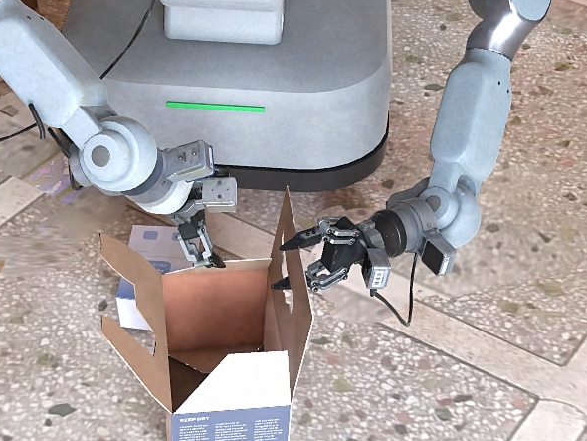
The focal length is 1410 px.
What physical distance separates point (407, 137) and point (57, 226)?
67.5 cm

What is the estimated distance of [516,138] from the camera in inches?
103.23

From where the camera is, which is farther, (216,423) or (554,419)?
(554,419)

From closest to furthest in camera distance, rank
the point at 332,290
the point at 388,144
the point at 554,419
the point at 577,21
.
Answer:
the point at 554,419 < the point at 332,290 < the point at 388,144 < the point at 577,21

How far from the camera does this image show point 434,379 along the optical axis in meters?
2.124

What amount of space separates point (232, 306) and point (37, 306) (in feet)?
1.077

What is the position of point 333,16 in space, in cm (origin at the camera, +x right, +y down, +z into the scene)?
(6.9, -35.0, 241.6)

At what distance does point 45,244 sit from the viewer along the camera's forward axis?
2.325 meters

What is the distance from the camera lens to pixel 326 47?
234.4 cm

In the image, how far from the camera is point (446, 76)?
2.779 meters

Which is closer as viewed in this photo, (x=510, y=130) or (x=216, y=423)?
(x=216, y=423)

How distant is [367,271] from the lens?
1.913 meters

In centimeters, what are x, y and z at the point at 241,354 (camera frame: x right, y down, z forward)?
(-6.7, 17.3, 182.3)

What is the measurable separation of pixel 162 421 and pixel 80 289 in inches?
12.46

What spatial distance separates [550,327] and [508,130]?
53.2 centimetres

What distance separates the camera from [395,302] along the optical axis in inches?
88.77

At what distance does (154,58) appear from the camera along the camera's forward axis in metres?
2.299

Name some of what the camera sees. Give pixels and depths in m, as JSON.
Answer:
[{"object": "large cardboard box", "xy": [240, 416], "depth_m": 1.849}]
